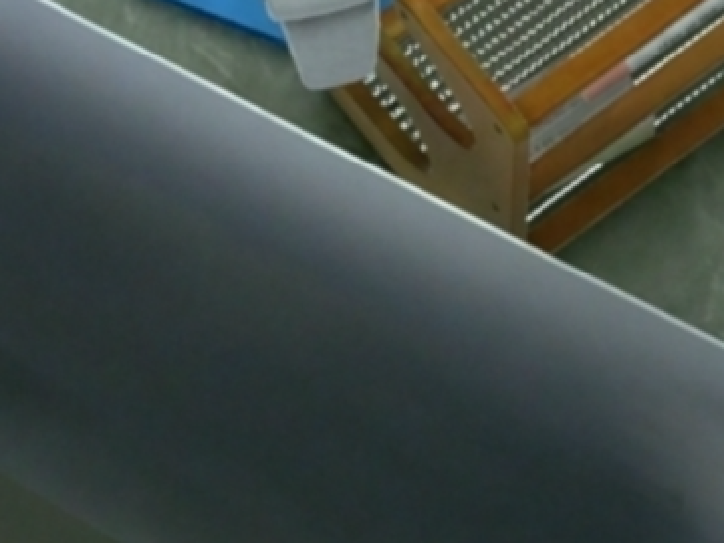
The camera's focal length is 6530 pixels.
the surface at (x=429, y=254)-the surface at (x=723, y=153) closer to camera - the surface at (x=429, y=254)
distance from the surface at (x=609, y=123) to the surface at (x=248, y=252) - 1.8 feet
the surface at (x=383, y=325) depth estimate - 10.5 feet
